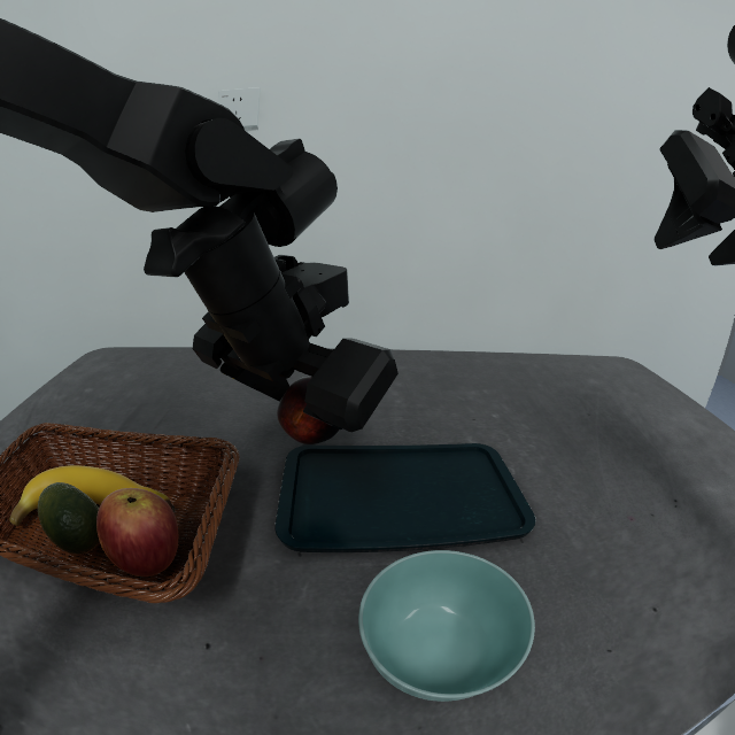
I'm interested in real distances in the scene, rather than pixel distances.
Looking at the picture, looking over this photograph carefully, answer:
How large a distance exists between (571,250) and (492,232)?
0.713 ft

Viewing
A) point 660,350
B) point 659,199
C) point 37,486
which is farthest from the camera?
point 660,350

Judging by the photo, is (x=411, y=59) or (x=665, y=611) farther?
(x=411, y=59)

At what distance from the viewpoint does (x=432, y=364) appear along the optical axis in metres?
0.75

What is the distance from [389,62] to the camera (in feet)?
1.92

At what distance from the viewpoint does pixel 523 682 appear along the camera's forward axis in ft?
0.64

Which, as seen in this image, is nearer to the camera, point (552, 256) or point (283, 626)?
point (283, 626)

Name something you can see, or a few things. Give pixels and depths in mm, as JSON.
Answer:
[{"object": "dark teal rectangular slab", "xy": [467, 500], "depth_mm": 385}, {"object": "mottled red fruit", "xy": [121, 523], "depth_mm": 225}, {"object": "green avocado", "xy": [60, 502], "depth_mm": 236}, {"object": "teal bowl", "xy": [457, 608], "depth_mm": 253}]

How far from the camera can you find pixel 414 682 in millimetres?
194

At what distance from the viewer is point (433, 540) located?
32.6cm

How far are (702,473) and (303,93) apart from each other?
985 mm

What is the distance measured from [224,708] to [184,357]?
66.8 cm

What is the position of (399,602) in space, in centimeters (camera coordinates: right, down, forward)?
(2.5, 18.3, 25.2)

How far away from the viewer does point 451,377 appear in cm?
69.9

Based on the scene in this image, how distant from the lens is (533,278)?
2.618ft

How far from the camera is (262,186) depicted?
0.19 m

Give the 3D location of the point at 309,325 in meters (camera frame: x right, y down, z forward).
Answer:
(-0.043, -0.031, 0.275)

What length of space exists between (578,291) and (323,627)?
2.922 feet
